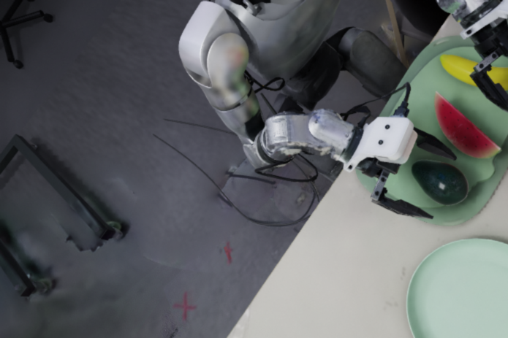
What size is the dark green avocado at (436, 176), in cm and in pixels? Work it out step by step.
Physical size ~ 8.6 cm
Endpoints: (420, 159), (461, 201)
Size in pixels = sqrt((461 - 420)**2 + (201 - 159)**2) = 59 px
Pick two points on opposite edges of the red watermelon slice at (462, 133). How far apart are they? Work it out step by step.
Physical size ~ 11.5 cm
Endpoints: (434, 108), (489, 157)
Size in pixels = sqrt((489 - 434)**2 + (157 - 108)**2) = 74 px
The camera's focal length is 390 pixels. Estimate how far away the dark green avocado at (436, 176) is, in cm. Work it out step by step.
Depth = focal length * physical size / size in pixels = 390 * 8.6 / 59 = 56.8 cm
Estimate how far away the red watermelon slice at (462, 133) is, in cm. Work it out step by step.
Depth = focal length * physical size / size in pixels = 390 * 11.5 / 74 = 60.6 cm
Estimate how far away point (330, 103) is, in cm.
162.3
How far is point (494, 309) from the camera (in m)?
0.528
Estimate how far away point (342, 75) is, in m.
1.646
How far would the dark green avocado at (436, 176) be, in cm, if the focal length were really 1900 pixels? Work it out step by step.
Depth = focal length * physical size / size in pixels = 1900 * 8.6 / 59 = 276.9 cm
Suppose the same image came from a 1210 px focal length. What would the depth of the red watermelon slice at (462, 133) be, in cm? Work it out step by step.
Depth = focal length * physical size / size in pixels = 1210 * 11.5 / 74 = 188.0 cm
